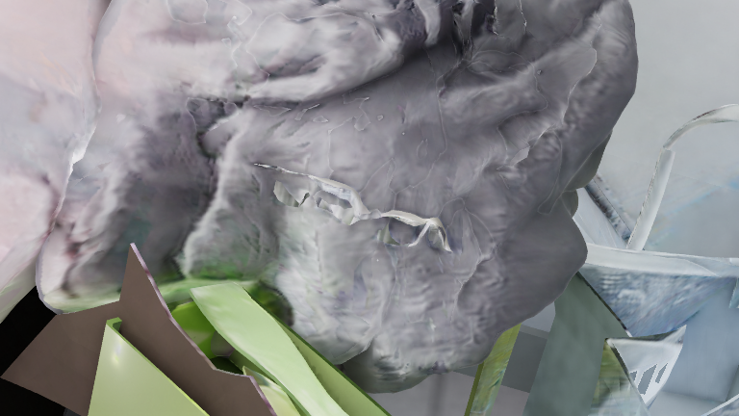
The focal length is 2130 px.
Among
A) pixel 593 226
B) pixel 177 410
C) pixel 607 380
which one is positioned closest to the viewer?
pixel 177 410

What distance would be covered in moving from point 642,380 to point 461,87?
335 mm

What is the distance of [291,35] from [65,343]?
26.5cm

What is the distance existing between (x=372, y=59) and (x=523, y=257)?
20.4 cm

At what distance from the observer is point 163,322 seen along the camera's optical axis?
1393 mm

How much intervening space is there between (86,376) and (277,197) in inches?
7.06

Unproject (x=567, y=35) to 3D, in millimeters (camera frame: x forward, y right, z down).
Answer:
(1529, 142, -124)

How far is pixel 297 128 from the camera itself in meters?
1.436

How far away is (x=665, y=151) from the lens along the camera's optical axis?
1753 millimetres

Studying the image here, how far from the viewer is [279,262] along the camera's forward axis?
1.485 m

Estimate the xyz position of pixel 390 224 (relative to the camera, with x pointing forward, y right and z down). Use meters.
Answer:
(1.480, 0.014, 0.012)

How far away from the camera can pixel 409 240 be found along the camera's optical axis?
58.41 inches

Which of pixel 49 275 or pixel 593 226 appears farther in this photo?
pixel 593 226

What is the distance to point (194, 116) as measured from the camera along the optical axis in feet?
4.708

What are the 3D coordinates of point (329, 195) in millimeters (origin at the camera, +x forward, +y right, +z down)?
(1460, -27, -8)

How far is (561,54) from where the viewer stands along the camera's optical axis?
1.518m

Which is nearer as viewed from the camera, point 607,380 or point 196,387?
point 196,387

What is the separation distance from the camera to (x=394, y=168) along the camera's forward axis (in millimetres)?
1461

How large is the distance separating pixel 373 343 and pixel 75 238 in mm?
230

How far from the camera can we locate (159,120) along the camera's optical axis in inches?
56.46

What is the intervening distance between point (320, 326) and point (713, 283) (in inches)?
17.33

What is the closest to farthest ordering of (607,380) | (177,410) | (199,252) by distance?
(177,410) < (199,252) < (607,380)
